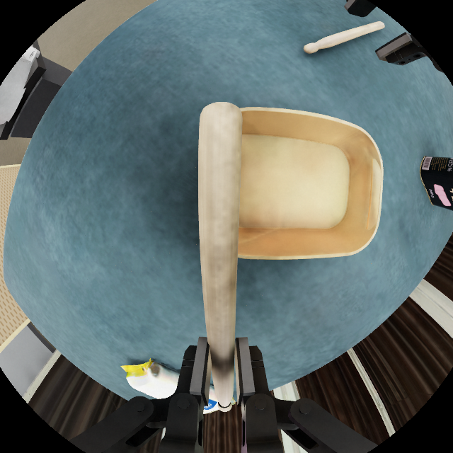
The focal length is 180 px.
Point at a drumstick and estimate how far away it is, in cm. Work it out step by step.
Pixel: (220, 270)
Endpoints: (200, 256), (237, 257)
Size in the image = √((237 − 200)² + (257 − 256)²) = 37 px
Actual size ≈ 1.4 cm
Depth = focal length × actual size ÷ size in the image = 180 × 1.4 ÷ 37 = 6.8 cm
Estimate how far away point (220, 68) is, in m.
0.145
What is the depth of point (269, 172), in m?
0.170
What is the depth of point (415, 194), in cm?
17.7
